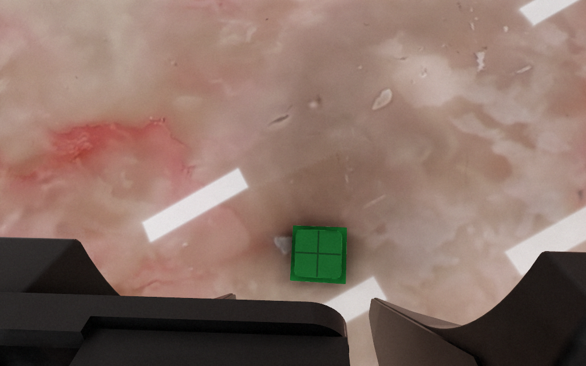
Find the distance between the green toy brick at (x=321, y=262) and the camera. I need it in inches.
Approximately 7.7 inches.

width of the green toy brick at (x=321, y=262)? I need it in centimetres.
Approximately 3.2 centimetres.

